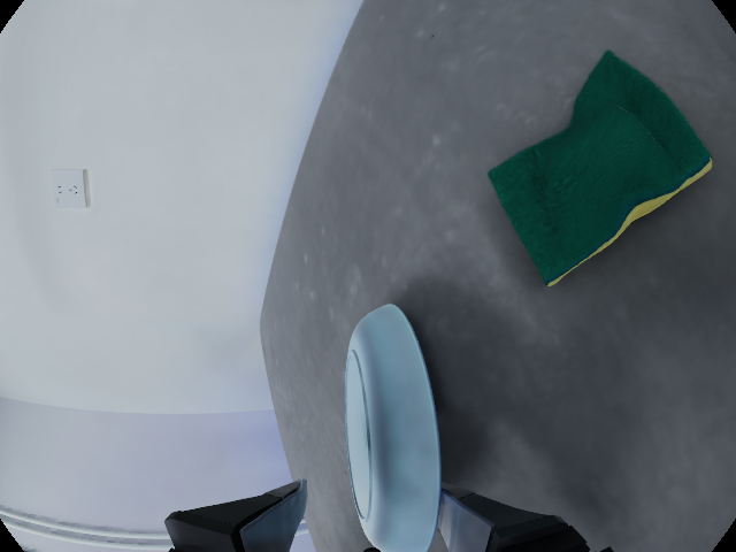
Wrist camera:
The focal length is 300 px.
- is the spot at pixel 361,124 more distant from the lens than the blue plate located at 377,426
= yes
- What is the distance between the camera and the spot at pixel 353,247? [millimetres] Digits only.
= 344
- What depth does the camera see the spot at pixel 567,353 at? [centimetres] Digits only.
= 13.2
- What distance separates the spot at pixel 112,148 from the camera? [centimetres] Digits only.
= 38.3
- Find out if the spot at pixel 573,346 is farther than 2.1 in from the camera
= yes
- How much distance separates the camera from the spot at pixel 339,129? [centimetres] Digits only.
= 40.1
